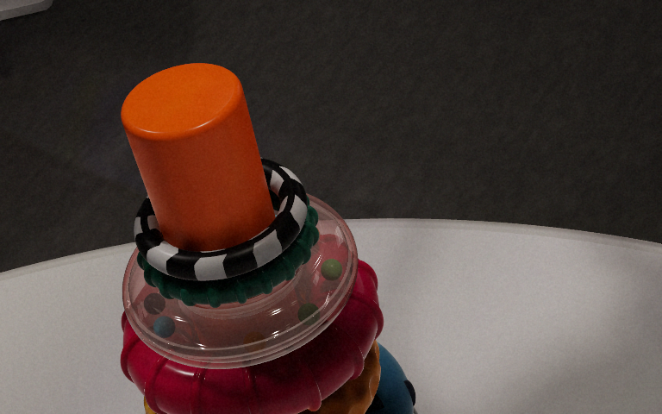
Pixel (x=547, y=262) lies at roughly 76 centimetres from the camera.
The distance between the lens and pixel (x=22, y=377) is 77 centimetres.
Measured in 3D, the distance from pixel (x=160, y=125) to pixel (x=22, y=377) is 25 centimetres.
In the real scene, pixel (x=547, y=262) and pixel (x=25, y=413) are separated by 23 centimetres, point to point.
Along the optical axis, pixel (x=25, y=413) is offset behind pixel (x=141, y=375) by 14 centimetres.
